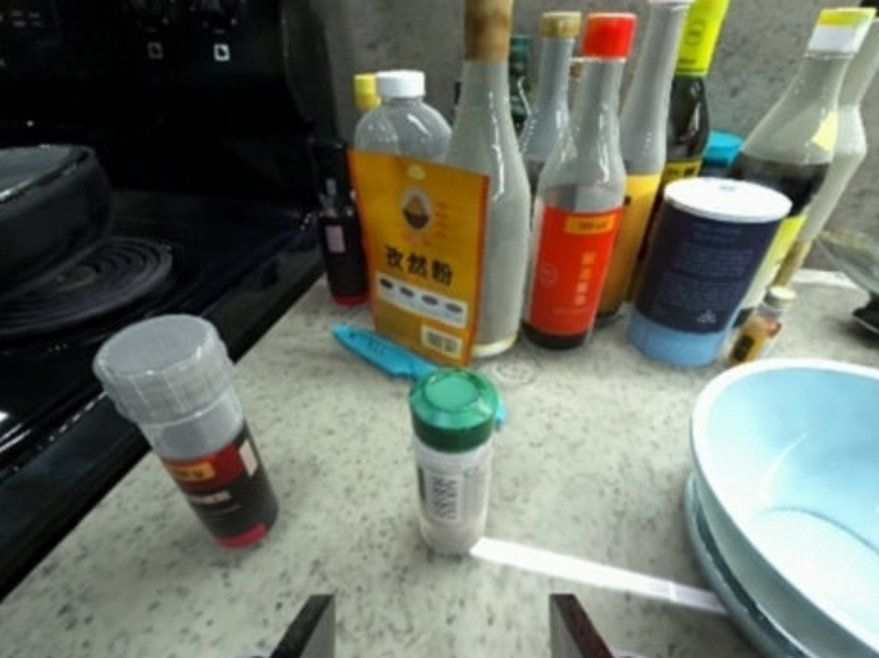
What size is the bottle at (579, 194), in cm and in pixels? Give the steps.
Real size: about 22.1 cm
Edge pixels: (549, 350), (607, 58)
Apparent size = sqrt((607 - 549)^2 + (350 - 58)^2) = 298 px
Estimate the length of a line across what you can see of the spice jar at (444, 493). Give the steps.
Real size: about 3.7 cm
Edge pixels: (416, 493), (488, 495)
Apparent size = sqrt((488 - 416)^2 + (495 - 493)^2) = 72 px
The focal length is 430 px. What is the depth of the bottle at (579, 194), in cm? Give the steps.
Depth = focal length * real size / apparent size = 430 * 22.1 / 298 = 31.9 cm
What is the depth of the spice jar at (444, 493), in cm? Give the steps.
Depth = focal length * real size / apparent size = 430 * 3.7 / 72 = 22.1 cm
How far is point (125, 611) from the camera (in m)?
0.23
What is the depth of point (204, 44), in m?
0.42
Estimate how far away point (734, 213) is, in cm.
30.7
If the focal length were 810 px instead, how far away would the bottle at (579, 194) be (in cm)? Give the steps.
Depth = focal length * real size / apparent size = 810 * 22.1 / 298 = 60.1 cm
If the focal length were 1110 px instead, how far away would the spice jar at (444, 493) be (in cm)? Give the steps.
Depth = focal length * real size / apparent size = 1110 * 3.7 / 72 = 57.0 cm
